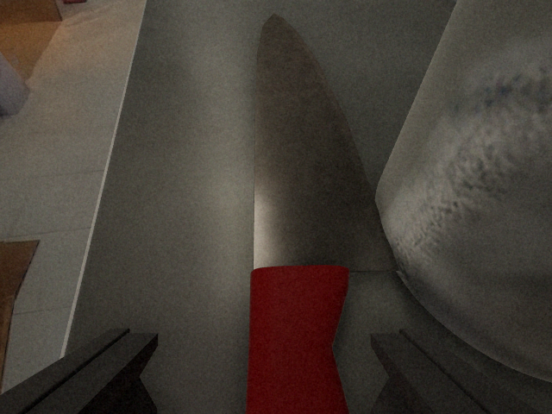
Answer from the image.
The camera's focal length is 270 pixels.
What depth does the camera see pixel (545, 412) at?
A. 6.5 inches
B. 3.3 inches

B

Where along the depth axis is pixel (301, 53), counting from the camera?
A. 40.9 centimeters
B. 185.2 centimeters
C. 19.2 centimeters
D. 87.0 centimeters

C

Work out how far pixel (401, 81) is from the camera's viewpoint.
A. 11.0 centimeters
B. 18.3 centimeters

B

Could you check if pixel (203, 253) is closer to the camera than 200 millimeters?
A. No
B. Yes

B

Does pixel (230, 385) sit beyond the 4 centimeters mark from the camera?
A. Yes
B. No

A

